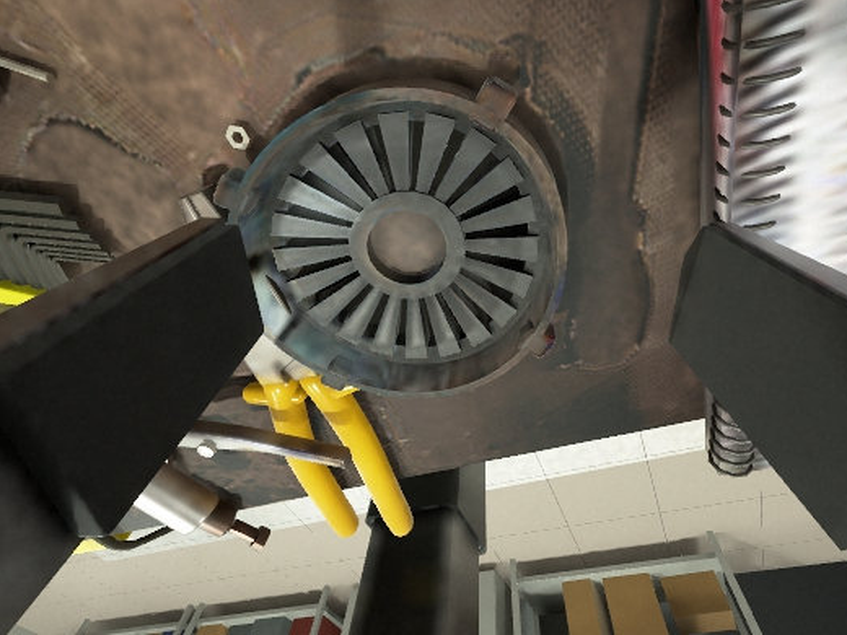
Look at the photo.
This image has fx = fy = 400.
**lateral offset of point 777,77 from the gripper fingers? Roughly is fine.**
3 inches right.

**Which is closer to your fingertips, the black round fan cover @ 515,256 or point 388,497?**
The black round fan cover.

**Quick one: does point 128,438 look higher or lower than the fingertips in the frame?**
Lower.

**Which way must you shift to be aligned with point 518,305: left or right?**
Right.

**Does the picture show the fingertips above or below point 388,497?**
Above.

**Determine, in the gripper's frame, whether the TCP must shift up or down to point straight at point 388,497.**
Down.

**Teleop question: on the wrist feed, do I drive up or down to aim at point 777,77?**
Up.

